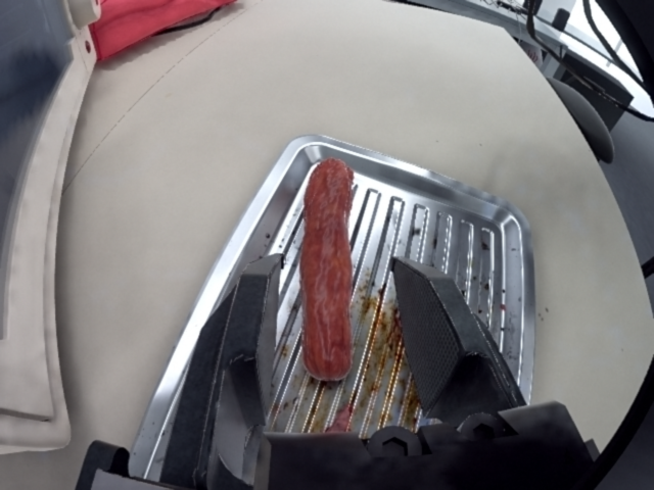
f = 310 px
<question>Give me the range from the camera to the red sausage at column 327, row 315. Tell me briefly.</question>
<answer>That's 98 millimetres.</answer>
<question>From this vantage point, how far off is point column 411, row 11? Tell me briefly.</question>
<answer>Roughly 358 millimetres.</answer>
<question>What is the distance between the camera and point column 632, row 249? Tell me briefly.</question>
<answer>Roughly 159 millimetres.</answer>
